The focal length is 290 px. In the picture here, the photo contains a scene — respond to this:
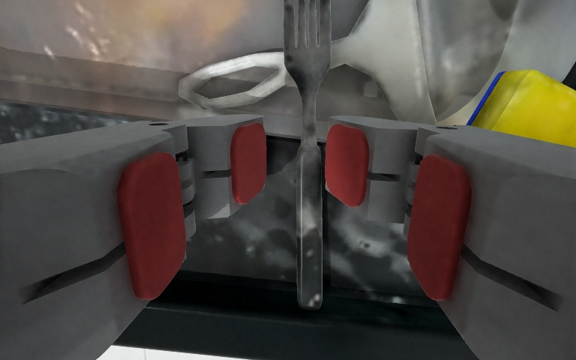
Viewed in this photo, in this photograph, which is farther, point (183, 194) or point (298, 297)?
point (298, 297)

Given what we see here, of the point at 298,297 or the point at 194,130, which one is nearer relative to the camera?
the point at 194,130

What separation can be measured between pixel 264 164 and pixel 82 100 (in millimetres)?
127

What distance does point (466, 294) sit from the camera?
5.5 cm

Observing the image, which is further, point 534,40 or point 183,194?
point 534,40

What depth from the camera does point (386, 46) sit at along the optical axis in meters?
0.16

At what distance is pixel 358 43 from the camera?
0.17m

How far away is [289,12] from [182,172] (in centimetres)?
10.1

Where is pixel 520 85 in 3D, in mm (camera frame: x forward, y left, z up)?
(121, -96, 39)

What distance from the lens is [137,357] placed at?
3.907 feet

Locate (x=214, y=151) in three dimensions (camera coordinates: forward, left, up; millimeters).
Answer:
(101, 25, 10)

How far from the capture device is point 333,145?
124 mm

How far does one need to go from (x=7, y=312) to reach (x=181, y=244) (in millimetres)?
36

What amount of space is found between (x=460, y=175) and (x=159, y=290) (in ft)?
0.22

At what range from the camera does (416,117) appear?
0.15 meters

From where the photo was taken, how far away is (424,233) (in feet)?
0.22

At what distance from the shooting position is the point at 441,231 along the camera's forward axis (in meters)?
0.06

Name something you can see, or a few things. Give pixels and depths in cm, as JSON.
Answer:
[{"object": "metal fork", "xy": [309, 172], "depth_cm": 14.7}]
